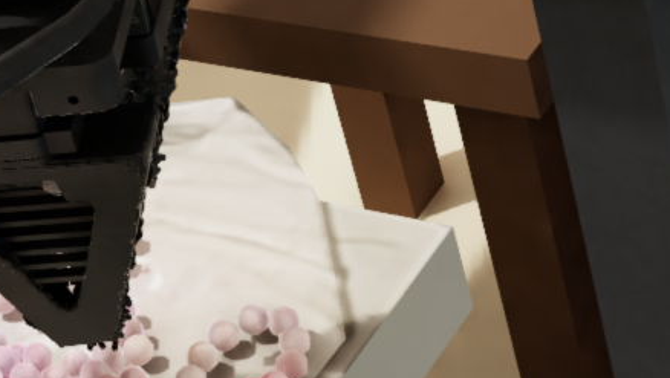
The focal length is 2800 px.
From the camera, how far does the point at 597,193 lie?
3.169 feet

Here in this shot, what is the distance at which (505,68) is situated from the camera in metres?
1.13

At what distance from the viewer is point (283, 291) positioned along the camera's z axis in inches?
30.04

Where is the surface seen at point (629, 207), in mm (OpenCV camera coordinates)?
(101, 6, 962)

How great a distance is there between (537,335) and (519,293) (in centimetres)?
2.5

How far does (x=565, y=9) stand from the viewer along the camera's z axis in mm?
917

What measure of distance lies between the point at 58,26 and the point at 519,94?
1.969 feet

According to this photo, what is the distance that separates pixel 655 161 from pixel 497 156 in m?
0.26

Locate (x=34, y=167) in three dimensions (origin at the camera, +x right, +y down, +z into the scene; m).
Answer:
(-0.066, -0.005, 0.612)

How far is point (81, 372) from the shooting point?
2.436 ft

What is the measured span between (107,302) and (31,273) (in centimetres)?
1.9

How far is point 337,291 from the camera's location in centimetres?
76.1

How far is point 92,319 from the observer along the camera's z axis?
0.67m

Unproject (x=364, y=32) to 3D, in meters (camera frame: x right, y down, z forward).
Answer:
(0.012, -0.065, 1.157)

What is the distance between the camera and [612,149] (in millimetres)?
948

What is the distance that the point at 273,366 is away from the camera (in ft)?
2.43
